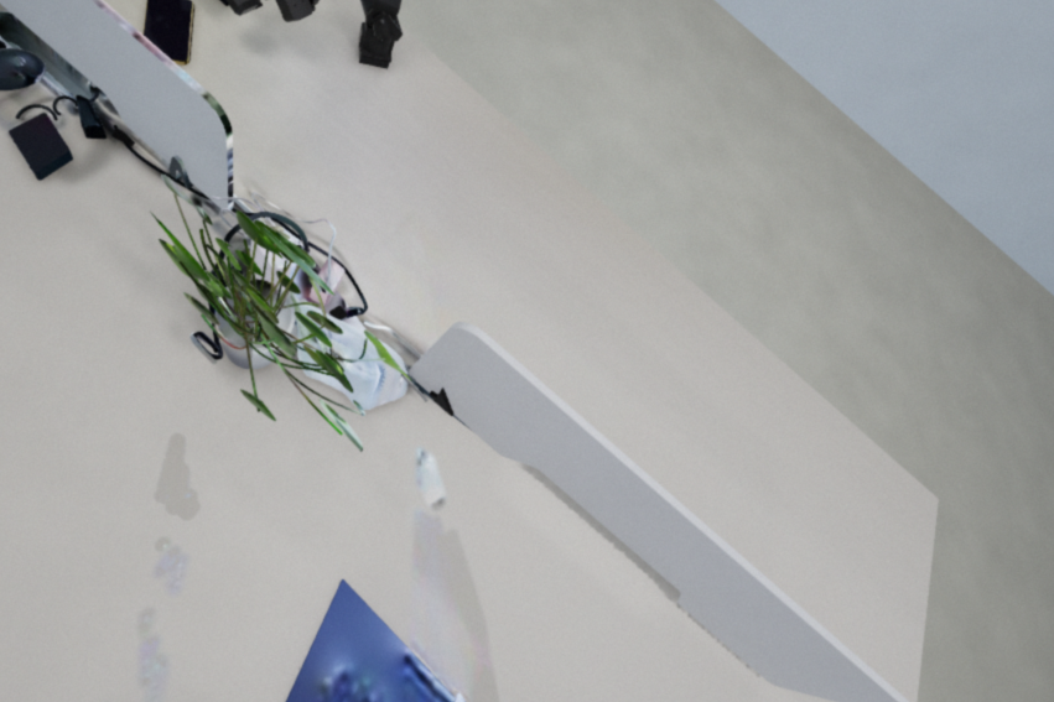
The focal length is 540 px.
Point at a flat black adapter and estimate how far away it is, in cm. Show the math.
Location: (45, 135)
Endpoints: (26, 121), (56, 169)
Apparent span = √((56 − 26)² + (169 − 121)²) = 57 px
Real span ≈ 8.5 cm
Distance from the camera = focal length × real span ÷ apparent span = 540 × 8.5 ÷ 57 = 80.5 cm
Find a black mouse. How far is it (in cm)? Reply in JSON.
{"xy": [10, 67], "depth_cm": 83.4}
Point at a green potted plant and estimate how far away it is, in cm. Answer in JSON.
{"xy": [243, 317], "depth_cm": 65.0}
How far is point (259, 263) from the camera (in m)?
0.809
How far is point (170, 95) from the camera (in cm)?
72.6
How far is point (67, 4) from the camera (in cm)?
71.8
